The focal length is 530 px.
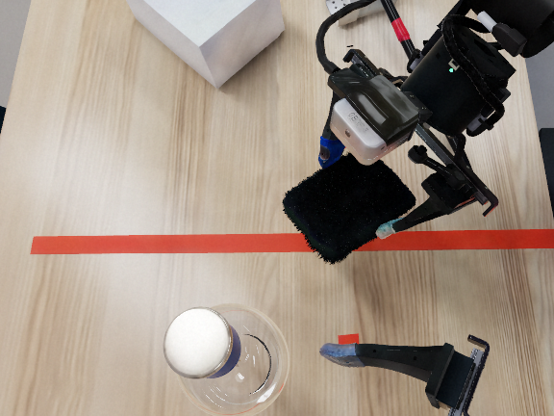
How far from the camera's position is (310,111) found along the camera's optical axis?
23.23 inches

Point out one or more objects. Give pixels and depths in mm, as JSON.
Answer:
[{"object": "black rod", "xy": [398, 22], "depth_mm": 584}, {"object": "stopper", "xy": [192, 346], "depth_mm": 353}]

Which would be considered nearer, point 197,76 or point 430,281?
point 430,281

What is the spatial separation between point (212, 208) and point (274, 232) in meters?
0.072

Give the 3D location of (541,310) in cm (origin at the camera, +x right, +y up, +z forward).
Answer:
(25.0, -9.7, 48.8)

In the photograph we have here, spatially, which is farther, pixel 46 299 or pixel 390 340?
pixel 46 299

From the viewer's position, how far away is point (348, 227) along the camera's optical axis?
44.1cm

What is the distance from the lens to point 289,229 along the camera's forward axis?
542mm

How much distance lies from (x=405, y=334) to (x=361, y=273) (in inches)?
2.82

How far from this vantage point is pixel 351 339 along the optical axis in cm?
49.6

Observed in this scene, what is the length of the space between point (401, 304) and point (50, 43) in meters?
0.520

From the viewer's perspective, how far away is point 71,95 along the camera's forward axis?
2.064 feet

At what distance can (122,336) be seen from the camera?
0.520 meters

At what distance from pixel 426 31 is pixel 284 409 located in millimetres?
446

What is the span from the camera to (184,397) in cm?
49.4

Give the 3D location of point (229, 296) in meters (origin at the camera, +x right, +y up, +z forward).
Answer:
(-0.047, -0.087, 0.524)

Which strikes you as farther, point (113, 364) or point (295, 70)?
point (295, 70)

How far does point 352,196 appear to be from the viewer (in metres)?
0.450
